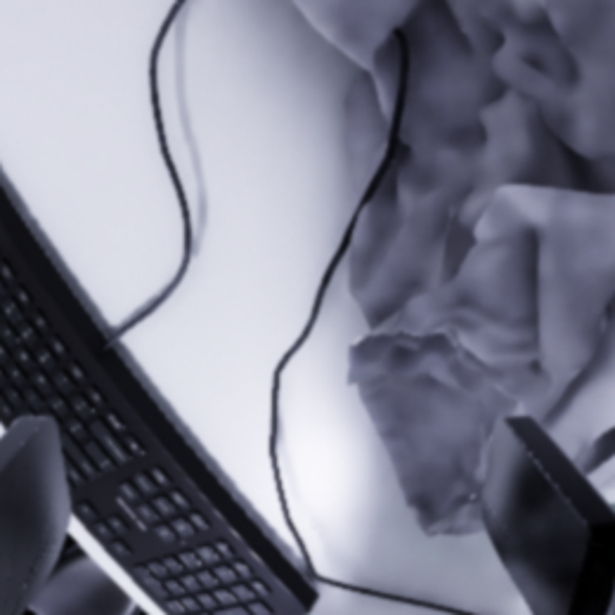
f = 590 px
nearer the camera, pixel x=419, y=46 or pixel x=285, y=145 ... pixel x=419, y=46
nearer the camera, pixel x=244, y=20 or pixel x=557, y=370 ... pixel x=557, y=370
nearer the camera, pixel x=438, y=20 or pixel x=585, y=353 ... pixel x=585, y=353
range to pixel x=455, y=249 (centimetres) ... 20.1
